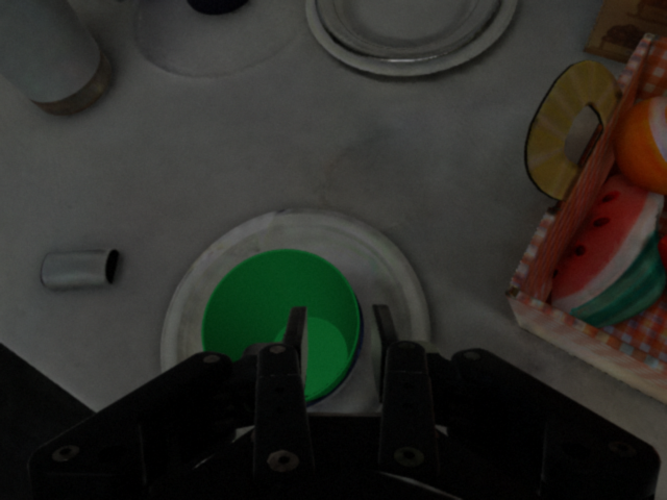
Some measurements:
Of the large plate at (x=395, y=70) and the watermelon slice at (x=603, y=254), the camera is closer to the watermelon slice.
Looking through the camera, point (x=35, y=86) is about 42.1 cm away.
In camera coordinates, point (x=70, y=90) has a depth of 43.5 cm.
